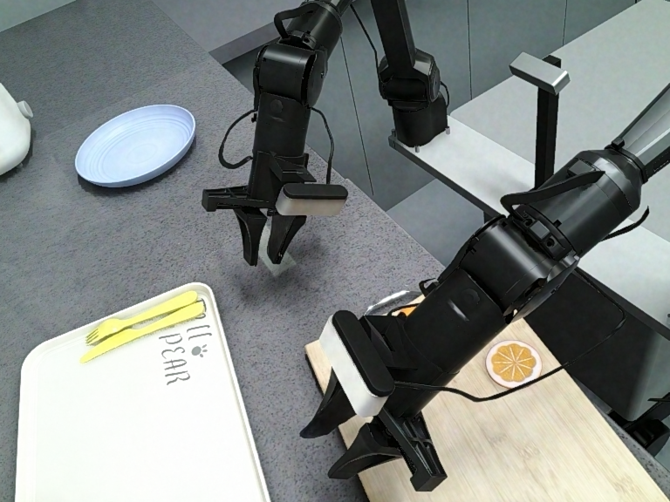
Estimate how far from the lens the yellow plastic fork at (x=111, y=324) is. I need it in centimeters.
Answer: 76.6cm.
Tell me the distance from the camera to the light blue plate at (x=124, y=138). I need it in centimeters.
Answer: 109.7cm or so.
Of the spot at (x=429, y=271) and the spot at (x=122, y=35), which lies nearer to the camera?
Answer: The spot at (x=429, y=271) is the nearer one.
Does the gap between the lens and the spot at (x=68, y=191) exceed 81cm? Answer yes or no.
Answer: yes
